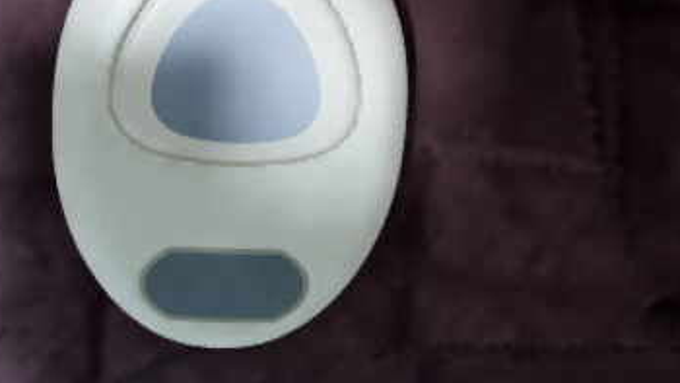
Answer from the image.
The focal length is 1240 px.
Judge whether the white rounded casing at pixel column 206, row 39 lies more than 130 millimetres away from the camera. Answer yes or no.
yes

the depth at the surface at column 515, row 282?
I'd estimate 218 millimetres.

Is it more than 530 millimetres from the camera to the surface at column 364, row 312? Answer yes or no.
no

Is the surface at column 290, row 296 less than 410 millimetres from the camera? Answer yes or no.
yes

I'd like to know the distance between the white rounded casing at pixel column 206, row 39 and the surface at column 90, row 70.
Around 18 millimetres, point to point.

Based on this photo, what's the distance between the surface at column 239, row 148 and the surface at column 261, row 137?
roughly 4 millimetres

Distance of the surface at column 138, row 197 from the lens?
It's about 185 millimetres away.

